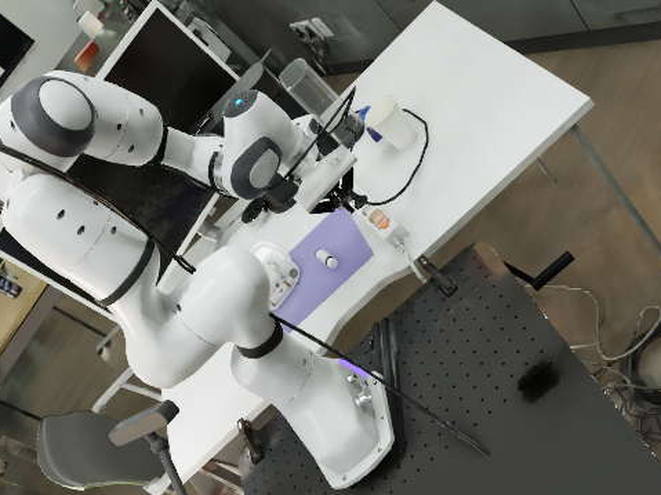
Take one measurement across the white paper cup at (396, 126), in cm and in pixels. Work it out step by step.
Real size: about 12.9 cm
Opposite edges: (374, 104), (413, 143)
Size in pixels = sqrt((413 - 374)^2 + (143 - 104)^2) = 55 px
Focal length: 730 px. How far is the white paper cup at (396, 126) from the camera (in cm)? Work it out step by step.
Distance = focal length * real size / size in pixels = 730 * 12.9 / 55 = 171.2 cm
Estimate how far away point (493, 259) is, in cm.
129.7
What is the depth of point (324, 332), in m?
1.579
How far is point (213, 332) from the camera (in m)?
1.053
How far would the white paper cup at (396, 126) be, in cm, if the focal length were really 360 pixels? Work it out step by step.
Distance = focal length * real size / size in pixels = 360 * 12.9 / 55 = 84.4 cm
